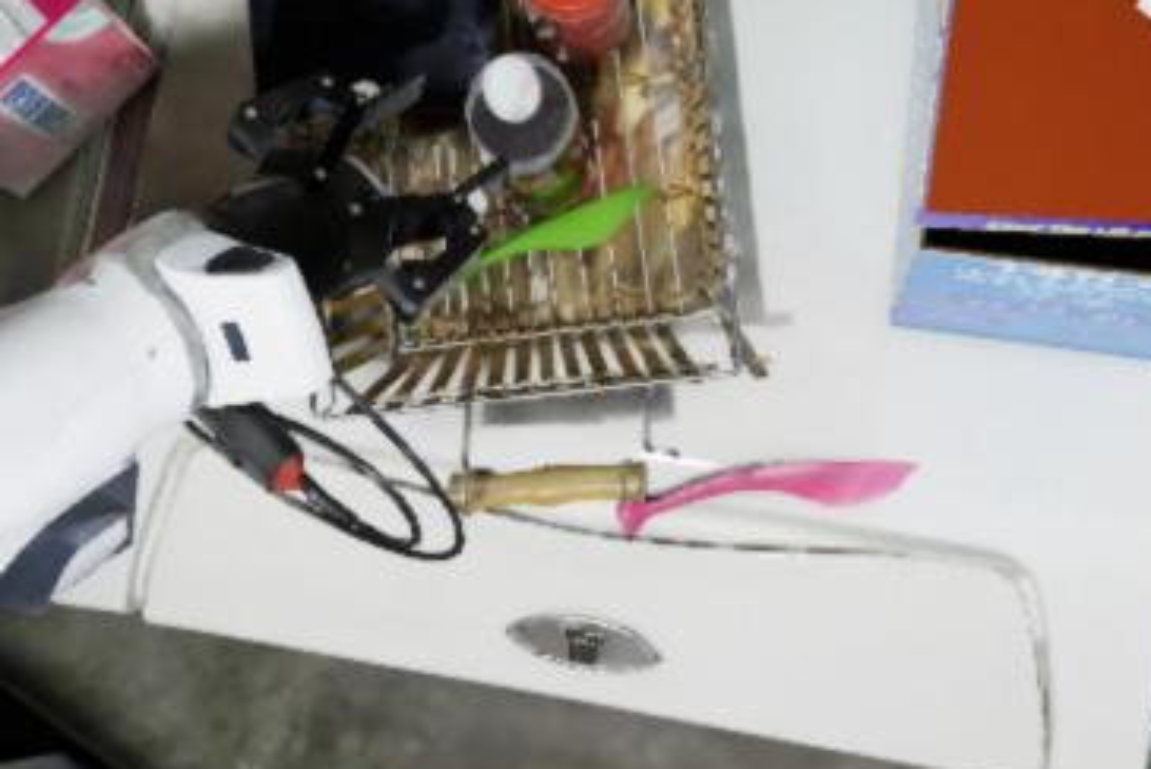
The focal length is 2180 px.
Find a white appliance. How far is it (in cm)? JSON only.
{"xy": [852, 647], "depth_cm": 129.7}
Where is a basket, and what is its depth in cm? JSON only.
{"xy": [624, 106], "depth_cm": 133.6}
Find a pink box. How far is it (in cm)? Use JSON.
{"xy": [17, 23], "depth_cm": 123.1}
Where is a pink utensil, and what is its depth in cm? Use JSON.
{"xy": [852, 488], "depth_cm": 127.1}
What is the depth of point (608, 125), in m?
1.33
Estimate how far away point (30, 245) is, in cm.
136.0
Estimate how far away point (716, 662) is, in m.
1.31
